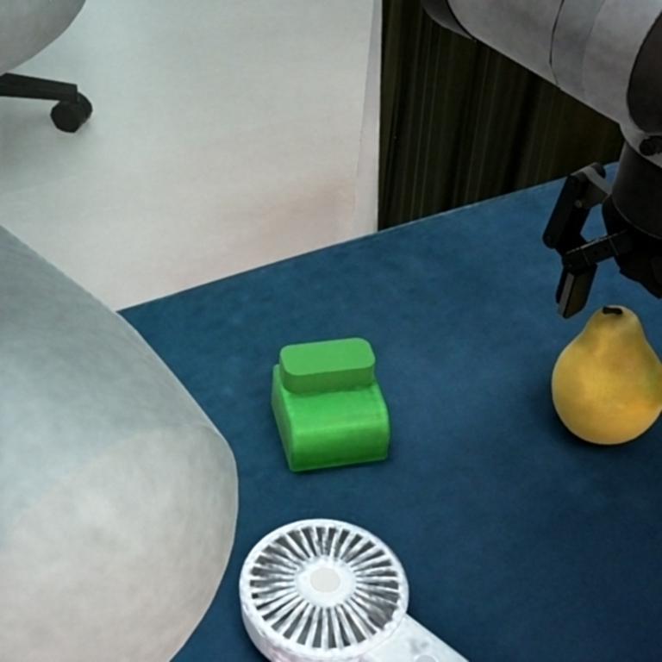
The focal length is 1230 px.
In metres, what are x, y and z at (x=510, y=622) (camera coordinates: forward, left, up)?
(0.703, -0.103, -0.168)

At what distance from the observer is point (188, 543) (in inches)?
11.36

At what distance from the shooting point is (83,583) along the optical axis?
0.883 feet

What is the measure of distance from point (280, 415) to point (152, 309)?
0.150m

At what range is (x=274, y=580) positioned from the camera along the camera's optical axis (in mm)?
694

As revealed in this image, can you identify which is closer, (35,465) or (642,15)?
(35,465)

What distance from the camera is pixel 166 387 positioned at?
0.302 meters

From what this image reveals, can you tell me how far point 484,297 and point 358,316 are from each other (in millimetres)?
99

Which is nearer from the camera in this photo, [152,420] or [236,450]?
[152,420]

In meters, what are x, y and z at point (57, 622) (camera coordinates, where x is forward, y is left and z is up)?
(0.269, 0.060, -0.064)

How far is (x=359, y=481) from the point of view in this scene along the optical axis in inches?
30.47

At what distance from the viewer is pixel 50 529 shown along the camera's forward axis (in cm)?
26.5

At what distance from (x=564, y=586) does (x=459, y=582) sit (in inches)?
2.45

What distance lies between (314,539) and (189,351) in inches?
8.04

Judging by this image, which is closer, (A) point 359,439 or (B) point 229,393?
(A) point 359,439

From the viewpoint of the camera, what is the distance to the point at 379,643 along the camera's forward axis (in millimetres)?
655

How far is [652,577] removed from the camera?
2.410 ft
